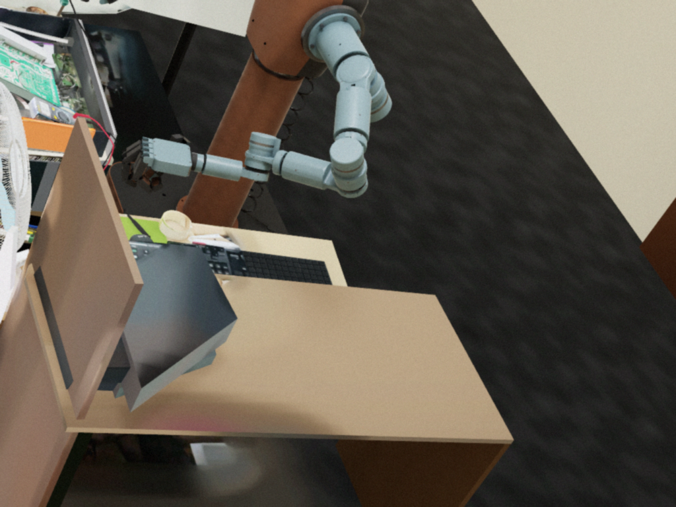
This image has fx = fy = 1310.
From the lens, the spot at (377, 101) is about 3.16 metres away.
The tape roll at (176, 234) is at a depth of 3.20 metres.
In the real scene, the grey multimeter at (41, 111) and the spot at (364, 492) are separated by 1.36 metres, point to point.
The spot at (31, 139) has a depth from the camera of 3.26 metres.
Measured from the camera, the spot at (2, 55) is 3.32 metres away.
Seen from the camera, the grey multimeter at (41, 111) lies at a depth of 3.24 metres.
